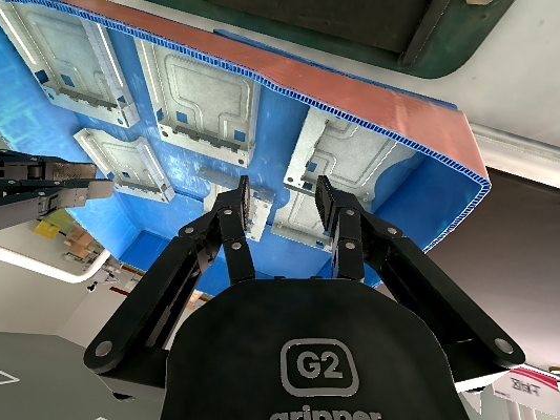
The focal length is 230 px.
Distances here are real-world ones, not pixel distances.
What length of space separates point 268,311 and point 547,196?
330mm

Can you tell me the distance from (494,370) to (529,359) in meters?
0.975

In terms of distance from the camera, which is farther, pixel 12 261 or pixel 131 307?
pixel 12 261

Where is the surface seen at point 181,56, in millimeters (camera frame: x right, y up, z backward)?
(-96, 149, -216)

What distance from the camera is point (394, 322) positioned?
2.65 inches

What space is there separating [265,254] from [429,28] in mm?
438

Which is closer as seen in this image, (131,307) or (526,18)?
(131,307)

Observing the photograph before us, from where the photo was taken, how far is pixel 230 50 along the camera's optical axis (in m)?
0.156

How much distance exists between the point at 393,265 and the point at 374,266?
0.46 inches

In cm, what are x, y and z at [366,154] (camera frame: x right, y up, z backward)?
(9.2, 6.0, -24.6)

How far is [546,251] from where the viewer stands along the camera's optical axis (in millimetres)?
300

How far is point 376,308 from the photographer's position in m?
0.071

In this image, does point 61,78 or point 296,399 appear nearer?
point 296,399

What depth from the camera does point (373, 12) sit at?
0.976 feet

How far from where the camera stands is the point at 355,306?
0.070m

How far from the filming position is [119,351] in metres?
0.059

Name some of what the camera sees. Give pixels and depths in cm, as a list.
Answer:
- silver metal accessory [30,25]: 23.3 cm

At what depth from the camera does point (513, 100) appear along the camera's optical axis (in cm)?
37.3
